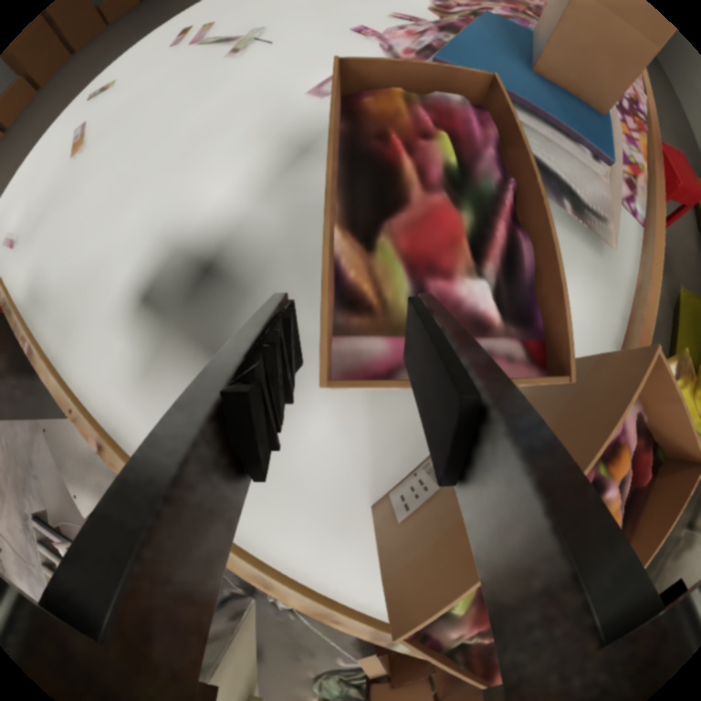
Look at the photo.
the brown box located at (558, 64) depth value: 0.191 meters.
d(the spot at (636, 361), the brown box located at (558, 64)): 0.341 meters.
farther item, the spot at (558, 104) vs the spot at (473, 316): The spot at (558, 104).
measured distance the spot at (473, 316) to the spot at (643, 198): 0.525 meters.
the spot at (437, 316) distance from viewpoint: 0.066 meters.
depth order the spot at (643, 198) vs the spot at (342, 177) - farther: The spot at (643, 198).
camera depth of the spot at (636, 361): 0.121 meters.
